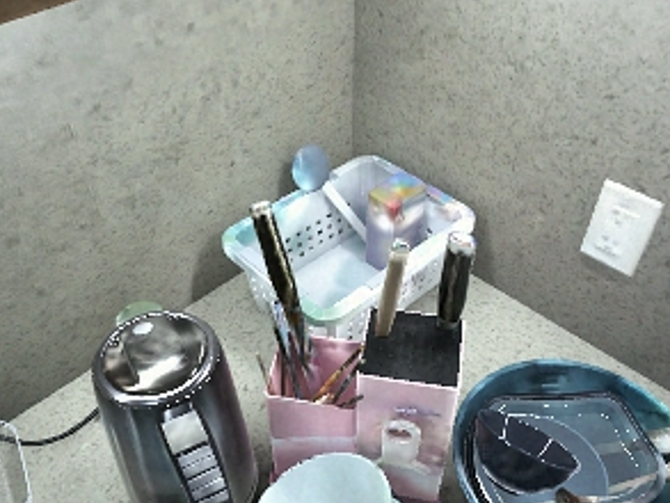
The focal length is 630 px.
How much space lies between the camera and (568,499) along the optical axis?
0.62 m

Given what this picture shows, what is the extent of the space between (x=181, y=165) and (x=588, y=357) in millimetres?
621

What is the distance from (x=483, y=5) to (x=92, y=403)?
2.344 feet

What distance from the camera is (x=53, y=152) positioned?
687 mm

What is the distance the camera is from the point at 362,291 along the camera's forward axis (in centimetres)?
81.5

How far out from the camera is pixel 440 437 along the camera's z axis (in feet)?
2.11

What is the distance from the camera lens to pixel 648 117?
2.295 ft

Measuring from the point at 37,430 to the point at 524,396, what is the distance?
61.6 centimetres

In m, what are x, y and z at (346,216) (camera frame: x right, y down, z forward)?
(0.018, -0.056, 1.012)

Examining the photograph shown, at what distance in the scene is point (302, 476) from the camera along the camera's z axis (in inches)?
26.71

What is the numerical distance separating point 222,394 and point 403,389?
176mm

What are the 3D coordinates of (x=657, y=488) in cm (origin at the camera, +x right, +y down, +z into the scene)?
(32.8, 24.2, 65.1)

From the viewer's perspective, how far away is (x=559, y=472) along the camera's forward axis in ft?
1.98

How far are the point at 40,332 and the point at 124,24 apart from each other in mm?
393

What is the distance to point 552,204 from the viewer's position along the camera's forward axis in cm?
84.6

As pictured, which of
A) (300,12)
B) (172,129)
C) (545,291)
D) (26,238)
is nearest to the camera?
(26,238)

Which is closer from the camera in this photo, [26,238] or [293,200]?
[26,238]

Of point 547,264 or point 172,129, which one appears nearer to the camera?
point 172,129

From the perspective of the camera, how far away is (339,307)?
2.607 ft

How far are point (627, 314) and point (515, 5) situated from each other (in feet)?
1.37

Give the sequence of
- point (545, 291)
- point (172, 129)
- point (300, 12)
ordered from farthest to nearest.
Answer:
point (545, 291) > point (300, 12) > point (172, 129)

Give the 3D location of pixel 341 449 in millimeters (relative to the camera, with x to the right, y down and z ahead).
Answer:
(7, 218, 691)

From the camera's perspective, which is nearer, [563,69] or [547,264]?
[563,69]
